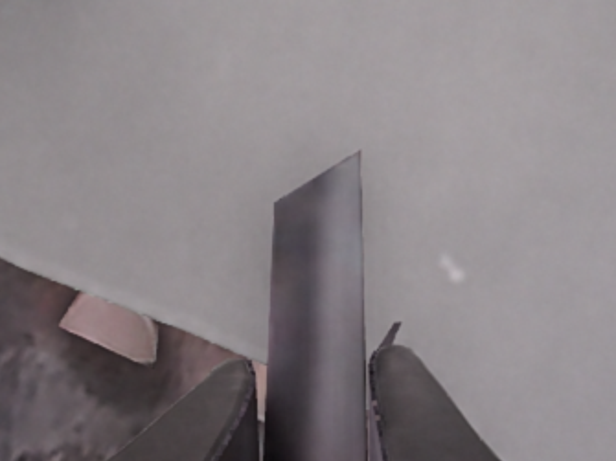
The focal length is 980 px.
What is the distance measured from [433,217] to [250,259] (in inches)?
1.15

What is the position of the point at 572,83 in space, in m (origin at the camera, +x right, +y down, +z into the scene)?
(0.043, -0.024, 0.157)

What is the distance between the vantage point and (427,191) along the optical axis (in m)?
0.154

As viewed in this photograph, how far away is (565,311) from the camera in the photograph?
0.151 m

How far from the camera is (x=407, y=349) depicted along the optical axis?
0.100 m

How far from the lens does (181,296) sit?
0.494ft

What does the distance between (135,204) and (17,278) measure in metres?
0.394

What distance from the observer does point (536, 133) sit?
156 mm

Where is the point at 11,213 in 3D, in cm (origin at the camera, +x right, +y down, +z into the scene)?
(-4.5, -0.2, 15.2)

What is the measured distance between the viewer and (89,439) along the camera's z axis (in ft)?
1.684

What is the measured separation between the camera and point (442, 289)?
15.2cm

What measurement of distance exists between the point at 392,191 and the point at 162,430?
0.263 ft

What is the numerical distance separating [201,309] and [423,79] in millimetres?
51

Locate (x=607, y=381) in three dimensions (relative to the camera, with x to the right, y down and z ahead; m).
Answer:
(0.047, 0.024, 0.150)

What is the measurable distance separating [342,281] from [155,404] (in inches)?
16.75

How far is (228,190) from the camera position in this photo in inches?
6.03

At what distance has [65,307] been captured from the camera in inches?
20.61

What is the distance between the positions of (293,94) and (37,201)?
0.043 meters
